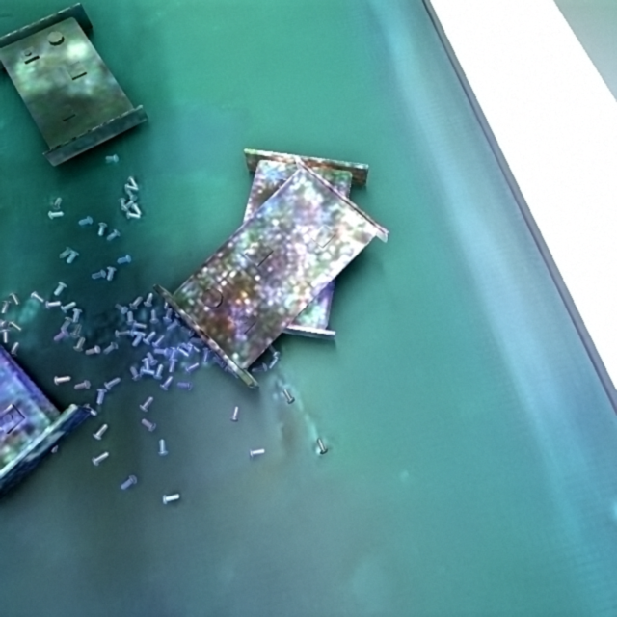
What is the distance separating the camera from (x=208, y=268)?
0.470 feet

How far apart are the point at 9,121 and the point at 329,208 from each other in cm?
14.0

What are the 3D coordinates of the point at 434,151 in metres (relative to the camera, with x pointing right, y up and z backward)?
(0.048, 0.060, -0.173)

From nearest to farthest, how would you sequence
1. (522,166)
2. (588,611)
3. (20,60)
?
(588,611) < (522,166) < (20,60)

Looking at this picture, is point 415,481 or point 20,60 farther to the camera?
point 20,60

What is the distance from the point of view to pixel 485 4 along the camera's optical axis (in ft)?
0.616

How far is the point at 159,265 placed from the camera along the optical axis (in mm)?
159

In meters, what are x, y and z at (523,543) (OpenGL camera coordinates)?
(0.061, -0.066, -0.127)

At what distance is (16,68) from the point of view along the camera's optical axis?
0.180 m

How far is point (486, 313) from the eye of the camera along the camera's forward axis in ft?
0.493

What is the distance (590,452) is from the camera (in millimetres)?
134

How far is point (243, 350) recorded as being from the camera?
136mm

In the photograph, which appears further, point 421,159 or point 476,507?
point 421,159

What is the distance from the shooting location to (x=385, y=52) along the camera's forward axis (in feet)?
0.625

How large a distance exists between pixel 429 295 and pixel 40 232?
14.2cm

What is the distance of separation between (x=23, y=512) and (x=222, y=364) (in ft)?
0.234

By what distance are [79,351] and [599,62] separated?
0.776 ft
